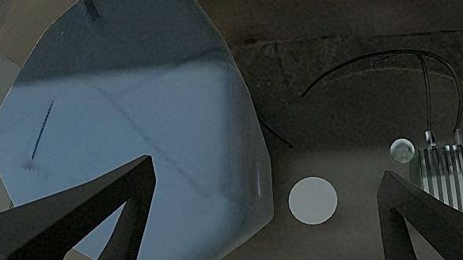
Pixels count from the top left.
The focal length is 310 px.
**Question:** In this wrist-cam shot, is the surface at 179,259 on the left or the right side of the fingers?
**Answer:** left

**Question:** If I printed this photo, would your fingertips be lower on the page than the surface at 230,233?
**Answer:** no

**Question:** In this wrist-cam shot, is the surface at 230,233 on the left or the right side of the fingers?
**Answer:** left

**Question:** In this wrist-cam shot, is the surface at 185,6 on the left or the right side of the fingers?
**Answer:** left

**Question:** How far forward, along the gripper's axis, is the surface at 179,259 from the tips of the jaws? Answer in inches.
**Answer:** 2.2 inches

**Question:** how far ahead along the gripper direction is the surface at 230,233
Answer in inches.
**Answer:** 3.2 inches

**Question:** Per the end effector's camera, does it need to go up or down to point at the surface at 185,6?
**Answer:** up

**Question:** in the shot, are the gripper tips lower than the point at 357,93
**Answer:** yes

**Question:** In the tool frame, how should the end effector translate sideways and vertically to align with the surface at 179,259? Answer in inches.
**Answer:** left 3.2 inches, then down 6.1 inches

